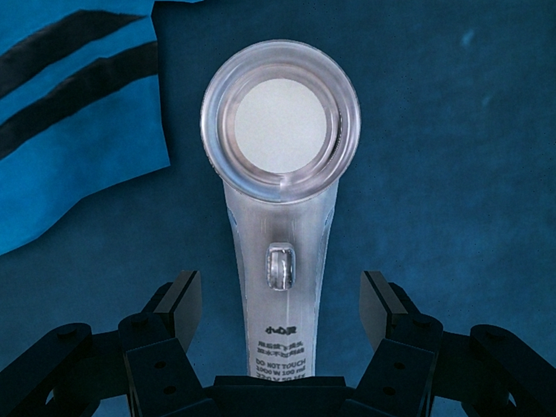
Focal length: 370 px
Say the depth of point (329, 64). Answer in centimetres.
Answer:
12.2 cm
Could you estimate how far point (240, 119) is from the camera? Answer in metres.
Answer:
0.117 m
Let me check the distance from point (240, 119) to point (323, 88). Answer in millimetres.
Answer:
30 mm
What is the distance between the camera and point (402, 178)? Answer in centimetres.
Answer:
23.0 cm
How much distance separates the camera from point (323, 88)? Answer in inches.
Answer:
4.8 in
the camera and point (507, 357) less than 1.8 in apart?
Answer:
No
